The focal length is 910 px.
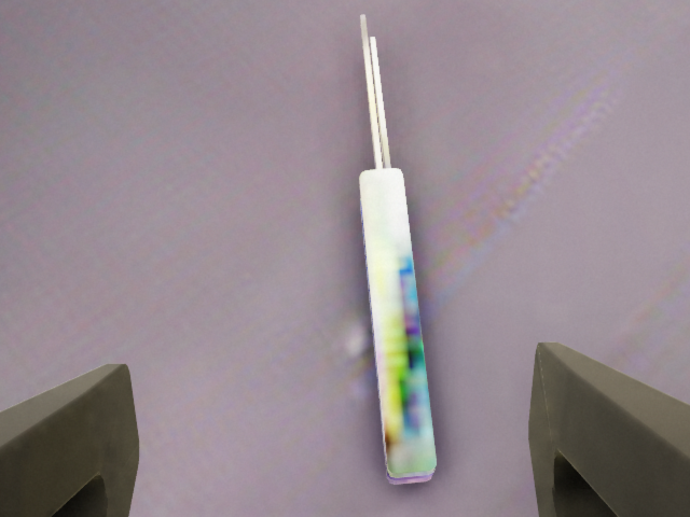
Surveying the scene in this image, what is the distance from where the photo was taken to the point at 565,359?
9.8cm

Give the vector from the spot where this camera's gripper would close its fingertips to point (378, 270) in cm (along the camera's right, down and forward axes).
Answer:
(0.8, -1.5, 6.4)

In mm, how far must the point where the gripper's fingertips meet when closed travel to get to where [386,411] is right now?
56

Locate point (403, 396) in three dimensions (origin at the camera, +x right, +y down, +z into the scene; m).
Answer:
(0.011, 0.026, 0.169)

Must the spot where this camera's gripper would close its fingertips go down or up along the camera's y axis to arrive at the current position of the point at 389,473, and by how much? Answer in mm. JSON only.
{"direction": "down", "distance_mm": 22}

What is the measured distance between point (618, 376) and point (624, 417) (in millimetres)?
14

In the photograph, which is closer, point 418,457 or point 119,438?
point 119,438

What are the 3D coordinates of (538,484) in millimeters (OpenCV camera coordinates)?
(23, 27, 108)

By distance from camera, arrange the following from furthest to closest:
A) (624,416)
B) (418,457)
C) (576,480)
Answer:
(418,457), (576,480), (624,416)

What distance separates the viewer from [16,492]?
7.9 centimetres

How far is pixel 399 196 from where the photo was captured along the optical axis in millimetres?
184

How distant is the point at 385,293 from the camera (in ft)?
0.580

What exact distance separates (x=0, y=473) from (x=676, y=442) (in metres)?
0.054

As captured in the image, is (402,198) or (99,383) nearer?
(99,383)

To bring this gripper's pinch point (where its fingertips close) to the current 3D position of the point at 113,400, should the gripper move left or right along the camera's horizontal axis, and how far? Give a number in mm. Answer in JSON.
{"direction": "left", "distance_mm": 25}

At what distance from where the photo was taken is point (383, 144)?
7.85 inches

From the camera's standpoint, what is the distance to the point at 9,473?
78 mm

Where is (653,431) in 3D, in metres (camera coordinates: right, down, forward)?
(0.024, 0.013, 0.070)

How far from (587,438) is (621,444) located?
10 millimetres

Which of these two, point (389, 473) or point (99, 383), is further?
point (389, 473)

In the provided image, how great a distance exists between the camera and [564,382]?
0.094 metres

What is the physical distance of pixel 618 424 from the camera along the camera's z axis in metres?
0.077

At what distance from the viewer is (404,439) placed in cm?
16.6

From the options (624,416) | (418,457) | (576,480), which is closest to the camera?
(624,416)

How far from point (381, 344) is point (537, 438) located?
0.066 m

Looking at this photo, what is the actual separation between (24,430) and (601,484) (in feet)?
0.170

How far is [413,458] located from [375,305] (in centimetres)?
3.0
